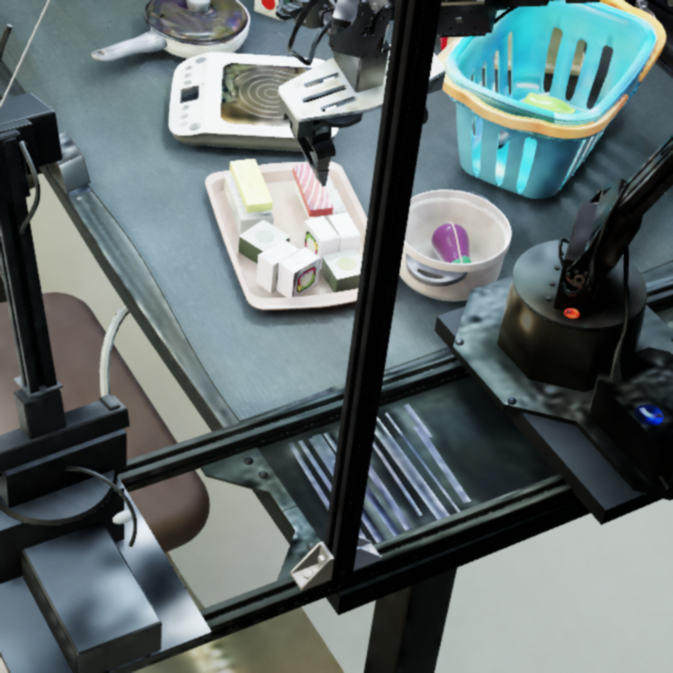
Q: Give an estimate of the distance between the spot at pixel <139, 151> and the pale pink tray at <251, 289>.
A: 0.25 m
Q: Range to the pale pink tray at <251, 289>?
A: 1.61 m
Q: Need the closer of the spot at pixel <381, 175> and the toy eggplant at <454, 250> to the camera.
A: the spot at pixel <381, 175>
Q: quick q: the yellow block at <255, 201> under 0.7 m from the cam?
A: no
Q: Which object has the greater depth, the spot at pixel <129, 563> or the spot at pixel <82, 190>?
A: the spot at pixel <82, 190>
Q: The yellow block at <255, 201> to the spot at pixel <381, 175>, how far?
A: 0.60 m
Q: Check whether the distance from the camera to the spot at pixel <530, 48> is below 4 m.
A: yes
